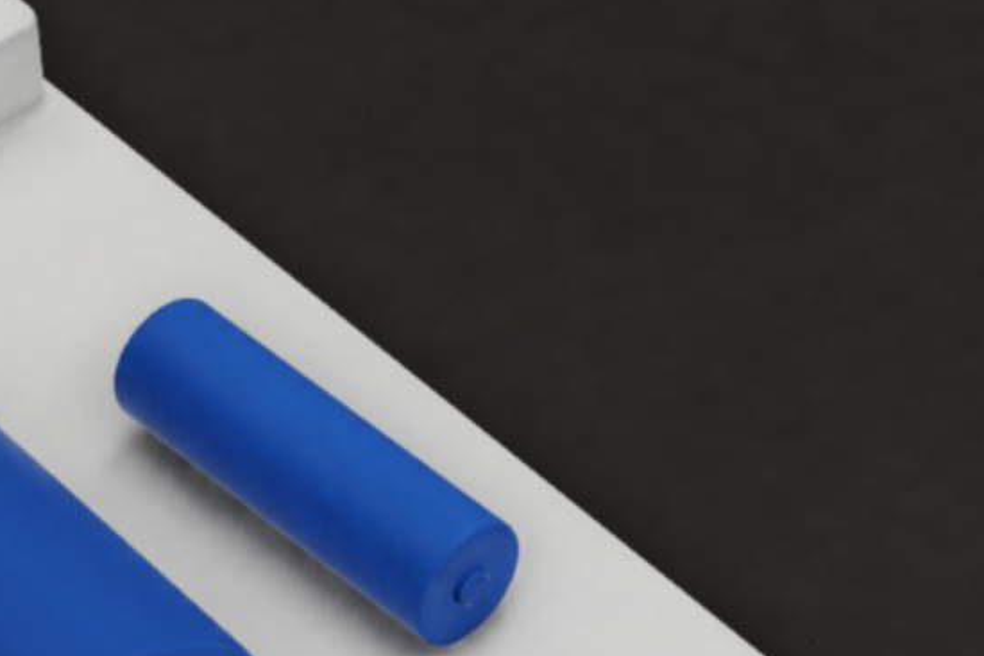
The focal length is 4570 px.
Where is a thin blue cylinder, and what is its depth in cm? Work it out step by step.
Location: (185, 397)
Edge pixels: (135, 330), (497, 606)
Size in the image = √((497 - 135)² + (606 - 330)²) = 455 px
Actual size ≈ 5.1 cm
Distance from the camera = focal length · actual size / size in the image = 4570 · 5.1 / 455 = 51.2 cm
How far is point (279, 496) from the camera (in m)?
0.49
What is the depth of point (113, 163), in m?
0.54
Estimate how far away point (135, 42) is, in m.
0.57
